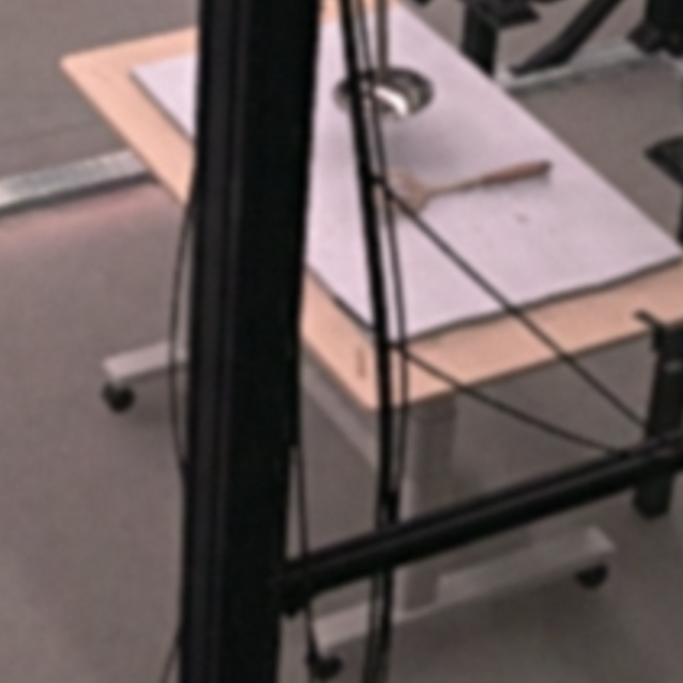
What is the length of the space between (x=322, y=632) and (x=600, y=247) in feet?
2.299

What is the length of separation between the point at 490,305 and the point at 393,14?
32.17 inches

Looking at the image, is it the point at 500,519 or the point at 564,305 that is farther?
the point at 564,305

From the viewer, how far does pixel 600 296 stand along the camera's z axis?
138.56 inches

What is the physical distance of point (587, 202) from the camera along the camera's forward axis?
367.4 cm

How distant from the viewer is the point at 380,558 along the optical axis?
2.483 m

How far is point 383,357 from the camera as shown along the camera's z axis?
240.5 centimetres

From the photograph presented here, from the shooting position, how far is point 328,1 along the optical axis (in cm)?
415.7

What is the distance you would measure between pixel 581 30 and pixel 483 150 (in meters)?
1.461

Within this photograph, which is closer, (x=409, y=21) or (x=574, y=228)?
(x=574, y=228)

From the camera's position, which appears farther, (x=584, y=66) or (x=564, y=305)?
(x=584, y=66)

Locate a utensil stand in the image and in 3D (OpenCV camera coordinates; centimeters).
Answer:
[396, 92], at (8.1, -36.8, 368.4)

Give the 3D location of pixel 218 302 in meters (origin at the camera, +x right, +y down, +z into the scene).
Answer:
(-0.111, -0.035, 2.245)

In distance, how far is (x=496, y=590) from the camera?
381.4 cm

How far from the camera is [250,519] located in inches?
93.56

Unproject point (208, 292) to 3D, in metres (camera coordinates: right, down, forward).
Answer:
(-0.120, -0.044, 2.257)

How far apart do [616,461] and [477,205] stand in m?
1.082

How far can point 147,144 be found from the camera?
3.767 m
